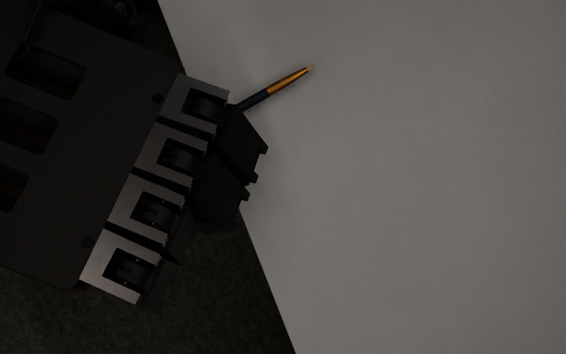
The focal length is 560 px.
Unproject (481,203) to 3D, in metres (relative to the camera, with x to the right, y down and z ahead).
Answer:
(0.151, 0.021, 0.426)

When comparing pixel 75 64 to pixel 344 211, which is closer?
pixel 75 64

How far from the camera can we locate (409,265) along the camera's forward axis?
1.375 ft

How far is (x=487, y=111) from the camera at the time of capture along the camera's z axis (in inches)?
16.93

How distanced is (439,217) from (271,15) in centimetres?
19.7

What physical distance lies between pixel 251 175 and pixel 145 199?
0.071 metres

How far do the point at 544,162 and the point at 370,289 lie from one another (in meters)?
0.167

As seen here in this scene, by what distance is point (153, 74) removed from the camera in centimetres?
28.3

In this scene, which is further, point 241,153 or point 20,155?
point 241,153

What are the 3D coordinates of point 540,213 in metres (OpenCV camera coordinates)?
(0.198, 0.028, 0.429)

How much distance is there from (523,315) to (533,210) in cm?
8.0

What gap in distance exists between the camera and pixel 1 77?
0.271m

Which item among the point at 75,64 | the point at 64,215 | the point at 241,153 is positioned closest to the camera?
the point at 64,215

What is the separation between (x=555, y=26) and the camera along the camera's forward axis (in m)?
0.438

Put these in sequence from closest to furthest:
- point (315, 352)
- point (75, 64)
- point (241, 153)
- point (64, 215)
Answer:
point (64, 215)
point (75, 64)
point (241, 153)
point (315, 352)

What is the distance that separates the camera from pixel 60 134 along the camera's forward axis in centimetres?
26.8

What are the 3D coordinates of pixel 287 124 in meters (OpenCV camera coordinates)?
(0.004, -0.039, 0.417)

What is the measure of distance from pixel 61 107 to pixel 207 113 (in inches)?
2.77

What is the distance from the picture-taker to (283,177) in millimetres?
415

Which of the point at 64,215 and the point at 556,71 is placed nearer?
the point at 64,215

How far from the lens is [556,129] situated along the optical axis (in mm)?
434

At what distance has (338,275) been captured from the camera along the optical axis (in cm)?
41.4

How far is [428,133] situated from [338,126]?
0.069 metres
